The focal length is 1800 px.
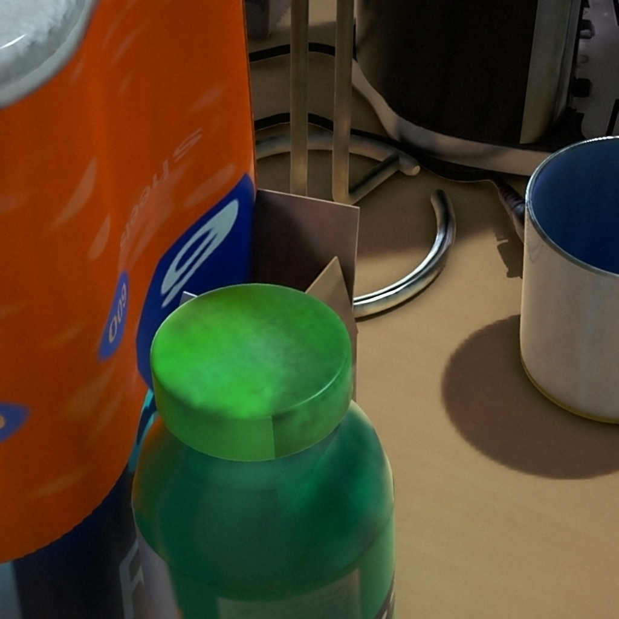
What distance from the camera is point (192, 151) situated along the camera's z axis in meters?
0.62

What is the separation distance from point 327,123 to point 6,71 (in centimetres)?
46.1

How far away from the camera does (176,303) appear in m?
0.65

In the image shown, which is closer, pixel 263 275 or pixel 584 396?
pixel 263 275

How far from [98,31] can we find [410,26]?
0.37m

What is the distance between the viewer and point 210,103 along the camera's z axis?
0.62 meters

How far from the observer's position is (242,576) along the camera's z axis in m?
0.55

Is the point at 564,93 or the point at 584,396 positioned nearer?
the point at 584,396

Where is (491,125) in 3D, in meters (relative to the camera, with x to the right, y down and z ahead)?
(0.089, -0.091, 0.886)

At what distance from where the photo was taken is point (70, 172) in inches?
20.45

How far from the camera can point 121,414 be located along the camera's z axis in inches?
23.68

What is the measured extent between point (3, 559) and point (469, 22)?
37.9 centimetres

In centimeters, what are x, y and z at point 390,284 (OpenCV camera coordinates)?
(3.8, -1.2, 84.7)

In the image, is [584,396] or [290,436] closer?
[290,436]

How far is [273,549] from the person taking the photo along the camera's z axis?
545mm

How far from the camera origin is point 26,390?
550mm

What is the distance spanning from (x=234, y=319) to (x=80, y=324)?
0.05 m
